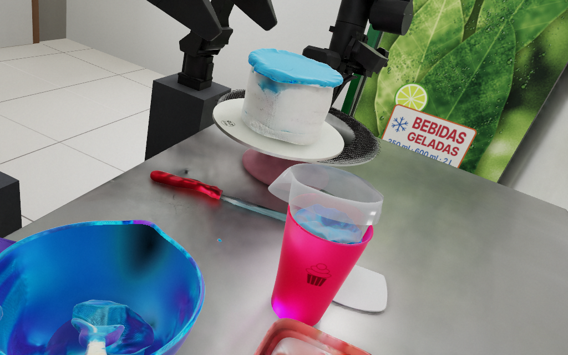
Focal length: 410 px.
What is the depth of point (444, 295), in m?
0.557
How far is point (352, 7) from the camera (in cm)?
73.8
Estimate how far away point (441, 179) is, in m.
0.902
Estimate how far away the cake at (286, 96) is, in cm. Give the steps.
Physical span ≈ 12.7 cm
Opposite edges: (246, 84), (329, 109)
Span in the image = √((329 − 246)² + (109 − 84)²) = 87 px
Distance from the camera = focal length × physical span ÷ span in the image = 410 × 12.7 ÷ 87 = 59.9 cm
